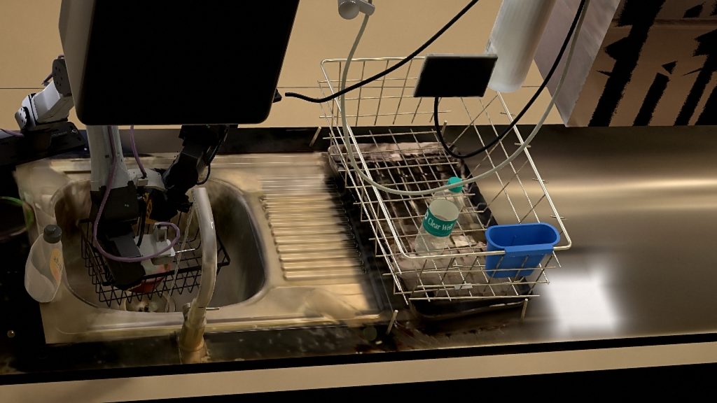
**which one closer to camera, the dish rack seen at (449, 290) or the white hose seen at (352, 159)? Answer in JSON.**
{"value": "white hose"}

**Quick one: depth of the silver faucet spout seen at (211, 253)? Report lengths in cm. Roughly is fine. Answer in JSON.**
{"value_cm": 303}

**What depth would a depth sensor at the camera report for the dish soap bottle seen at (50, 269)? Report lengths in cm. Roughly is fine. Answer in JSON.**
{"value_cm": 308}

